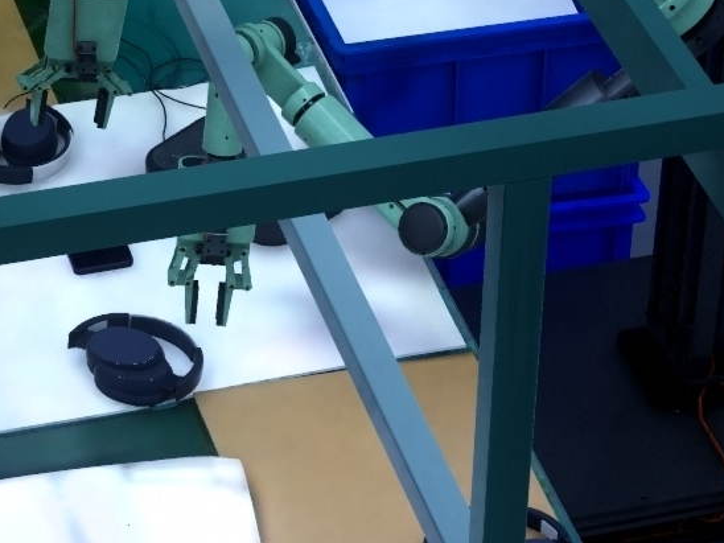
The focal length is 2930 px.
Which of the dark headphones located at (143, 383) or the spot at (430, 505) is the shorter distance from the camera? The spot at (430, 505)
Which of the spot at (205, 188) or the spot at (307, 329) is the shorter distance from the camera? The spot at (205, 188)
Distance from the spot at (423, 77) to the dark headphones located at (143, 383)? 96cm
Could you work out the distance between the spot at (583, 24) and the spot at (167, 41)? 62cm
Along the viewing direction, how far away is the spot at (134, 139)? 403cm
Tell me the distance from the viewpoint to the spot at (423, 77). 433cm
